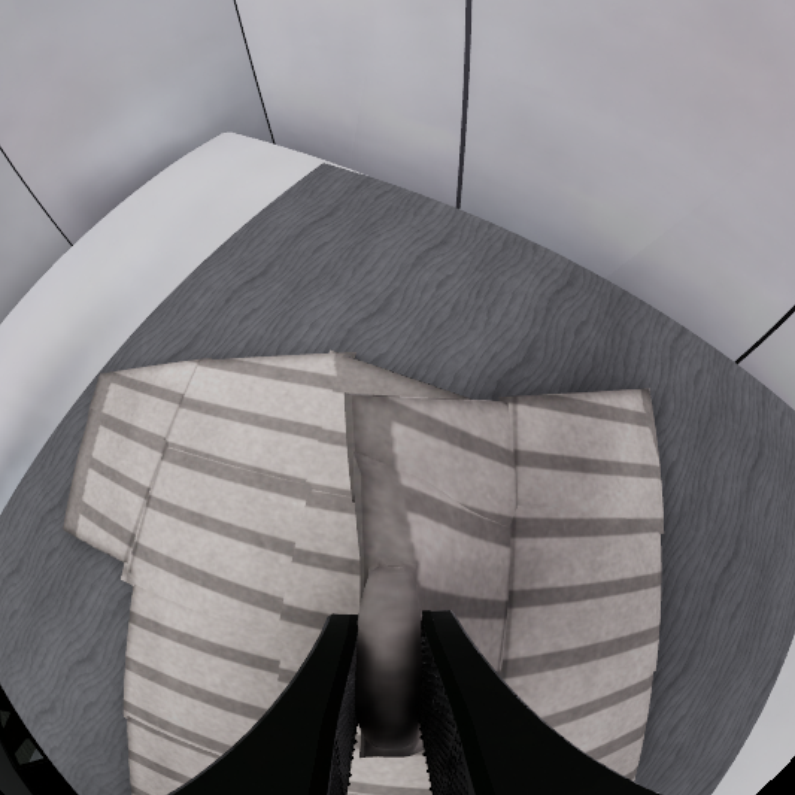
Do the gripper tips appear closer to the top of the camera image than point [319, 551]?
no
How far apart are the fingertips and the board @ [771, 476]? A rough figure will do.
24 centimetres
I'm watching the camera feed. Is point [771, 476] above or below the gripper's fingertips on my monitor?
above
